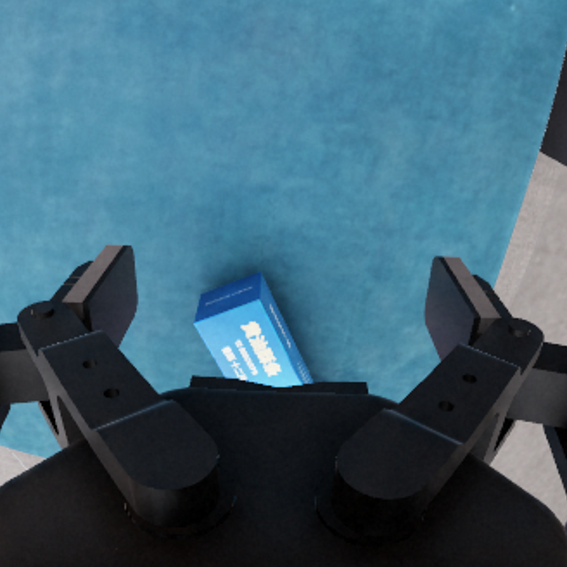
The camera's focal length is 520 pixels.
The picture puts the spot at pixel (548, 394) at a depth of 0.101 metres.
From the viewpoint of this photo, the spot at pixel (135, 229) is 0.398 metres away.
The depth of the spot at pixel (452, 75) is 0.343 metres.
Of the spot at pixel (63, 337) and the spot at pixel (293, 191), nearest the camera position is the spot at pixel (63, 337).
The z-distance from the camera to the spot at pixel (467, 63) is 0.338 metres.
